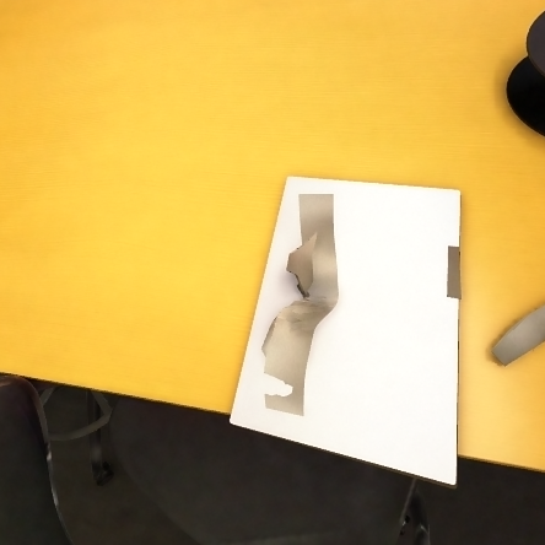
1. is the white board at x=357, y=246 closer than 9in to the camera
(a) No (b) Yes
a
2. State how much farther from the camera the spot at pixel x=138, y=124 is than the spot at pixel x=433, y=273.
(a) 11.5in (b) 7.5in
b
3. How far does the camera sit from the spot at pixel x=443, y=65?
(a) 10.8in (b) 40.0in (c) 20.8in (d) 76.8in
c
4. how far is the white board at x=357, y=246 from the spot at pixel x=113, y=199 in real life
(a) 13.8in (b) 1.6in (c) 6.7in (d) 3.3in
a
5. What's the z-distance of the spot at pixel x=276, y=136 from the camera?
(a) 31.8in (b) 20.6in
b
